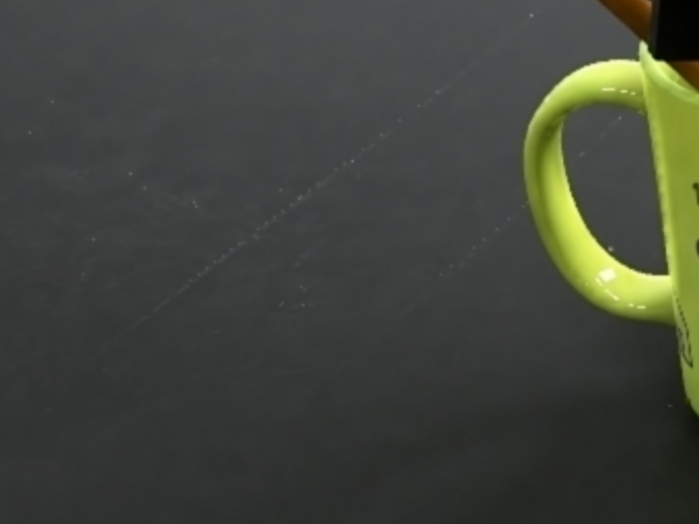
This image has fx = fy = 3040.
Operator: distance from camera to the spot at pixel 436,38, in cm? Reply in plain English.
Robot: It's about 97.2 cm away.
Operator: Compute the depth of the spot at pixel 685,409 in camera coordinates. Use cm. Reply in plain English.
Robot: Roughly 75.5 cm.
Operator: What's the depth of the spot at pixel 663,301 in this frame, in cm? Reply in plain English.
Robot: It's roughly 76.0 cm from the lens.
